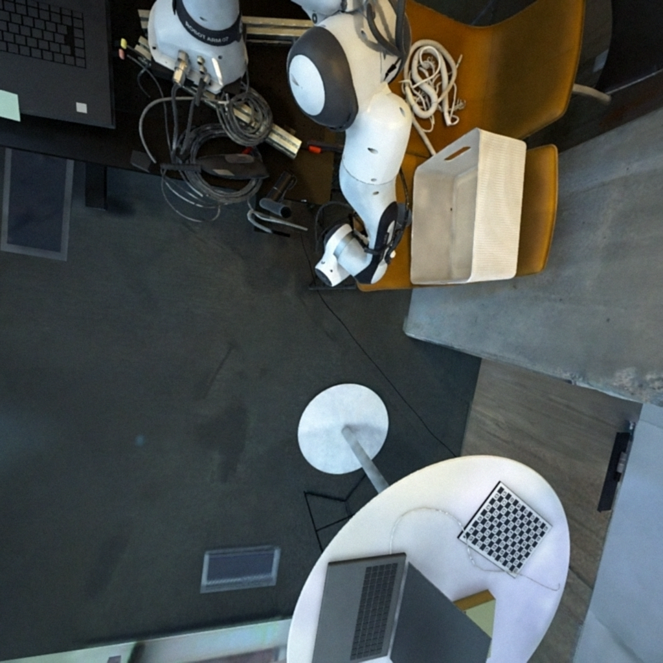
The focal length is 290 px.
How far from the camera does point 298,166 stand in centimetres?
87.9

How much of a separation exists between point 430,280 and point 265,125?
0.70 metres

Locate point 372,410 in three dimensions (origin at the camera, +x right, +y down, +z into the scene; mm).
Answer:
(262, 500, 1862)

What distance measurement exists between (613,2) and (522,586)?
227.9cm

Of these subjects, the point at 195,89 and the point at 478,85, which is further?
the point at 478,85

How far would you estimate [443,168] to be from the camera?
957 millimetres

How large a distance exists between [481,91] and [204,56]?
0.90m

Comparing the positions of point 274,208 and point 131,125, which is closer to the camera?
point 274,208

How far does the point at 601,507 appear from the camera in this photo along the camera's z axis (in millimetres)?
1222

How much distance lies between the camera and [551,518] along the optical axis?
36.66 inches

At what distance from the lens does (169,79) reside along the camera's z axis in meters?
0.73

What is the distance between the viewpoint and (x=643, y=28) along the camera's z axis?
116.0 cm

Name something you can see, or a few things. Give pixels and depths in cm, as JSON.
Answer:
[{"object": "laptop", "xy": [353, 636], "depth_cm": 76.5}, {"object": "beige rope", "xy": [436, 44], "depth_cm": 93.3}, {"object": "calibration chart", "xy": [506, 521], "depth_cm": 87.0}, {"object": "white bin", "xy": [489, 179], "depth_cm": 74.2}, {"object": "thick white rope", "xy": [432, 111], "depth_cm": 96.2}]

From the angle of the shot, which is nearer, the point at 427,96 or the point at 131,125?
the point at 131,125

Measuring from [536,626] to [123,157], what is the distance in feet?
6.29

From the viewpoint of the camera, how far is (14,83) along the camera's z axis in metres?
0.61

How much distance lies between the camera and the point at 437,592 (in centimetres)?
70.1

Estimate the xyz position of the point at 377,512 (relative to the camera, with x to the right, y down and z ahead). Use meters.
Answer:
(0.118, 0.460, 0.745)
